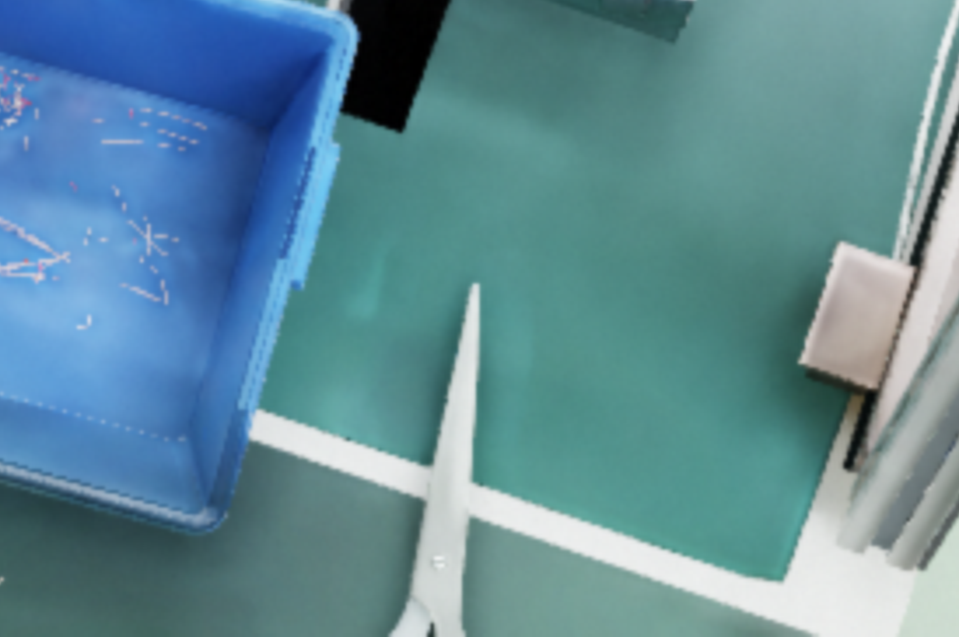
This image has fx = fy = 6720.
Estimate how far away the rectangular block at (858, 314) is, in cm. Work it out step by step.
True size ≈ 3.8 cm
Opposite edges: (834, 388), (878, 255)
Size in pixels = √((878 − 834)² + (388 − 255)²) = 140 px
Depth = focal length × true size / size in pixels = 6720 × 3.8 / 140 = 182.4 cm
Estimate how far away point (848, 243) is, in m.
1.83
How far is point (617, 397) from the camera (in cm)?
181.0
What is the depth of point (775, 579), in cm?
179.6
